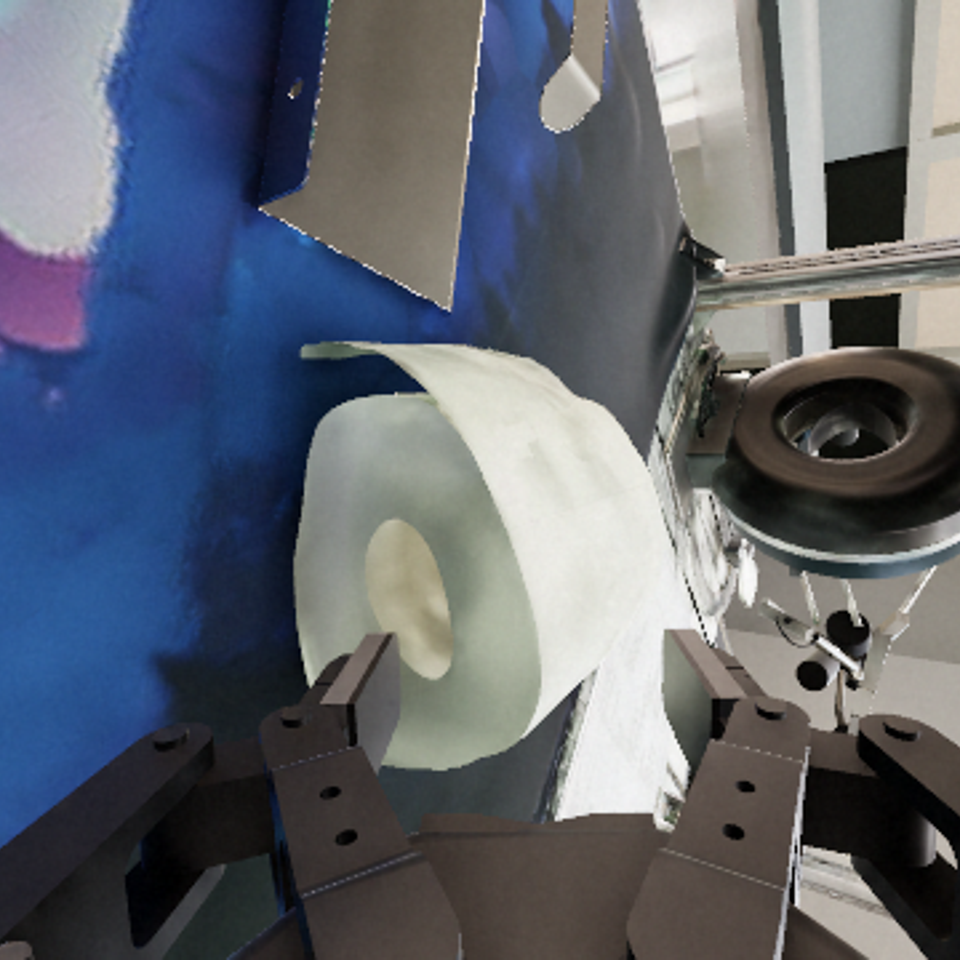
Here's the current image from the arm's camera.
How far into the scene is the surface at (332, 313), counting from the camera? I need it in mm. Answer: About 213 mm
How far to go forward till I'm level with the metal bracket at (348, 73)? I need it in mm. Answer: About 88 mm
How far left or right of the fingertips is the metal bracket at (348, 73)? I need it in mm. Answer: 62 mm to the left
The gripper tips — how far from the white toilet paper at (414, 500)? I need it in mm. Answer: About 57 mm
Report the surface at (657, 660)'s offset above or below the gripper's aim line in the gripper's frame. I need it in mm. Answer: 161 mm down
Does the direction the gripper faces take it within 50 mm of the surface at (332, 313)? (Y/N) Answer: N
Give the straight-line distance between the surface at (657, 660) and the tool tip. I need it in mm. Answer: About 413 mm
